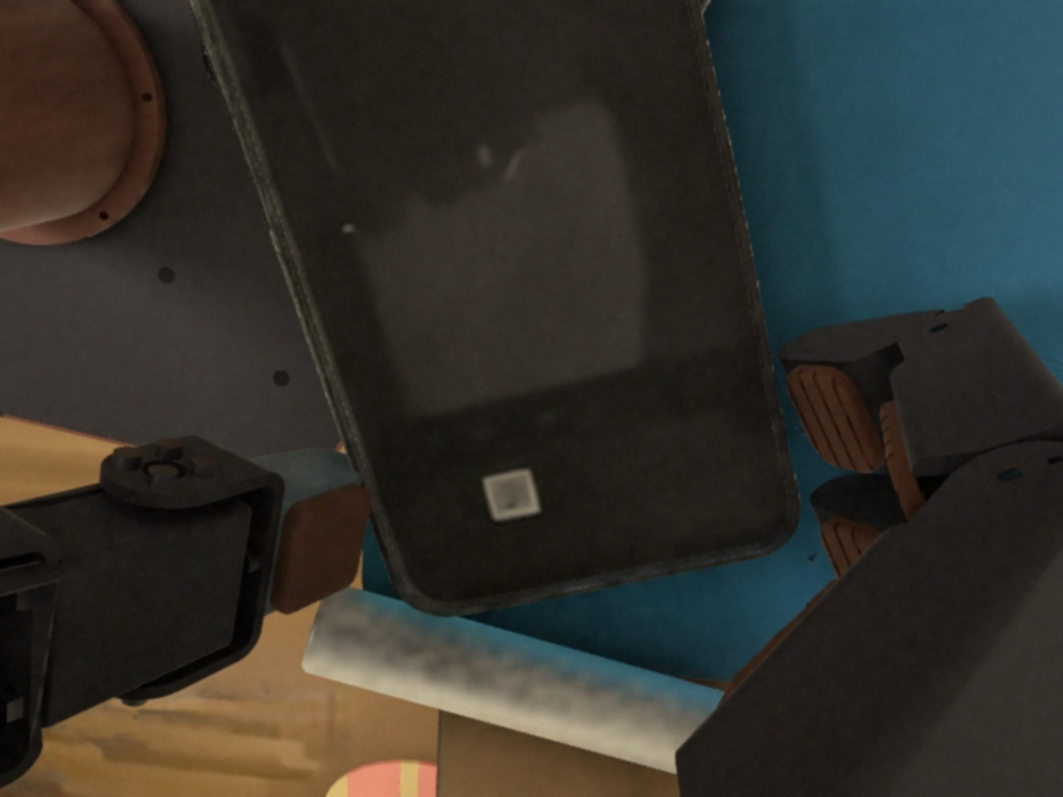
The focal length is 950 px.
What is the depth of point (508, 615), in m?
0.212
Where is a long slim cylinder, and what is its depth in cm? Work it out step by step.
Pixel: (645, 711)
Edge pixels: (499, 725), (524, 635)
Span in the image = √((524 − 499)² + (725 − 635)²) = 93 px
Physical span ≈ 1.9 cm
Depth = focal length × physical span ÷ span in the image = 950 × 1.9 ÷ 93 = 19.4 cm
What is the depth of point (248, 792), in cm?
115.5
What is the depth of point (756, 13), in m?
0.172
